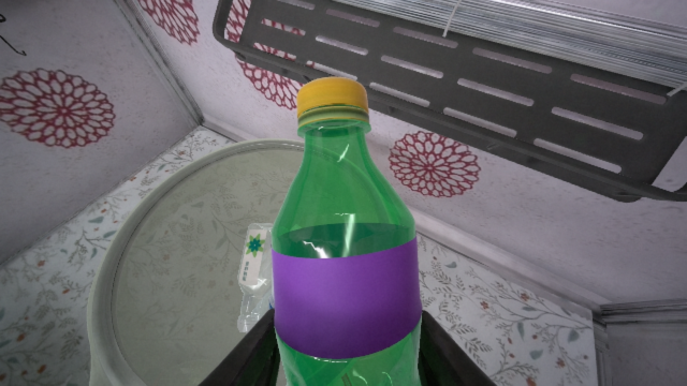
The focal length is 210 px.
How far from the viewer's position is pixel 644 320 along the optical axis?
0.39m

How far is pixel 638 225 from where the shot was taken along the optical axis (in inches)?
11.97

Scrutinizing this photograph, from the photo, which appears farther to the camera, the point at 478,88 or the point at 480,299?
the point at 480,299

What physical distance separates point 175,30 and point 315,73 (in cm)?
49.9

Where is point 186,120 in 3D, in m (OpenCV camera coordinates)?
(-0.526, -0.242, 0.710)

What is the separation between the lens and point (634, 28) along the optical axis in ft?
0.54

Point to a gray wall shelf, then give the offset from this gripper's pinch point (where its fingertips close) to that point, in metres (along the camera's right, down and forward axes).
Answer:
(641, 158), offset (0.259, -0.087, 0.095)

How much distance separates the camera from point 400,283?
6.9 centimetres

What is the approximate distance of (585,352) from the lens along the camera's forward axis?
1.308 ft

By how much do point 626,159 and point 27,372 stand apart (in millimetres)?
869

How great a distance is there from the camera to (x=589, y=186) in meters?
0.20

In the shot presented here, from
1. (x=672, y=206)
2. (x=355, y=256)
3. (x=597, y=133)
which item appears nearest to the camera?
(x=355, y=256)

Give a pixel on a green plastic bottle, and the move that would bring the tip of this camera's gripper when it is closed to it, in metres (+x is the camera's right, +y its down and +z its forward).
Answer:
(324, 322), offset (-0.008, -0.018, -0.029)

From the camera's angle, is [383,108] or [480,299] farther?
[480,299]

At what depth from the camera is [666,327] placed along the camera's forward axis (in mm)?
375

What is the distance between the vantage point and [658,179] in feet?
0.83

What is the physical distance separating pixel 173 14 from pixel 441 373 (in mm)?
697

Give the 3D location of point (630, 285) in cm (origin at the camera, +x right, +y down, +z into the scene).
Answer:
(52.0, 16.8, 38.4)

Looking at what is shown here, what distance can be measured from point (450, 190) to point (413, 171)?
8.3 centimetres
